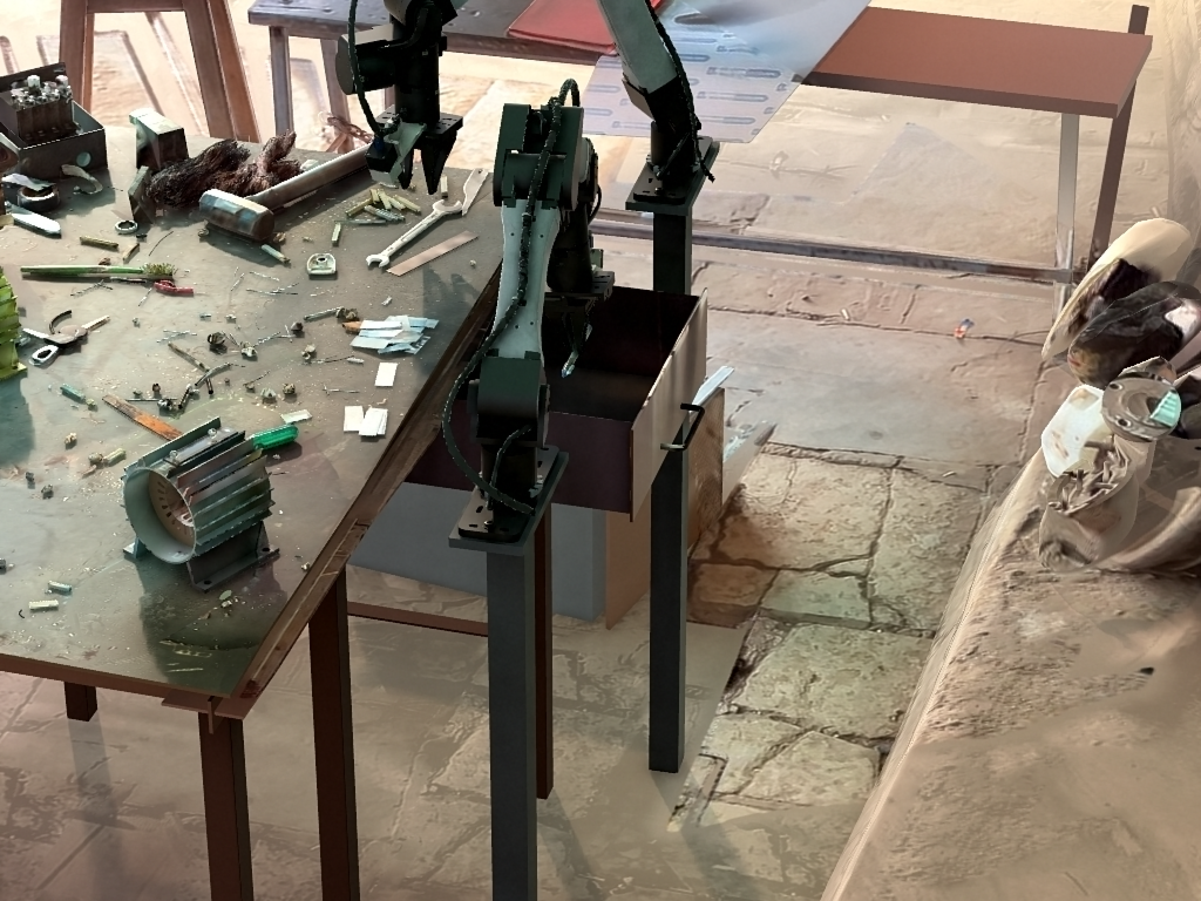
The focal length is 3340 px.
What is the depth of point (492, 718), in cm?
387.8
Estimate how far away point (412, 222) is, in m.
4.346
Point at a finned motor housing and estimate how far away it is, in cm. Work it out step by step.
Pixel: (219, 509)
Edge pixels: (124, 553), (267, 471)
Size in the image = sqrt((267 - 124)^2 + (553 - 471)^2) = 165 px
Real size ≈ 18.6 cm
Distance from the camera = focal length * real size / size in the image = 3340 * 18.6 / 165 = 376.5 cm
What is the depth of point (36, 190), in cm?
437.1
